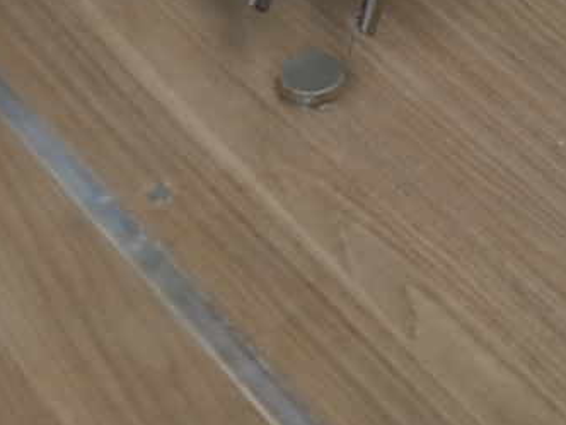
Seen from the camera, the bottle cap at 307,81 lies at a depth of 114.7 cm.
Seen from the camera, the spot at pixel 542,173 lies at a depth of 110.5 cm.
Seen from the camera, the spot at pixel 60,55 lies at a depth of 119.2 cm.
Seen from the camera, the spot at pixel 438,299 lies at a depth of 104.2 cm.
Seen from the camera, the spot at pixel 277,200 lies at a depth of 109.8 cm.
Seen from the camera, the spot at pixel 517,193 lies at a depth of 109.4 cm.
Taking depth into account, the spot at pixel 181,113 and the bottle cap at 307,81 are 7.8 cm apart.
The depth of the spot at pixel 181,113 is 115.2 cm.
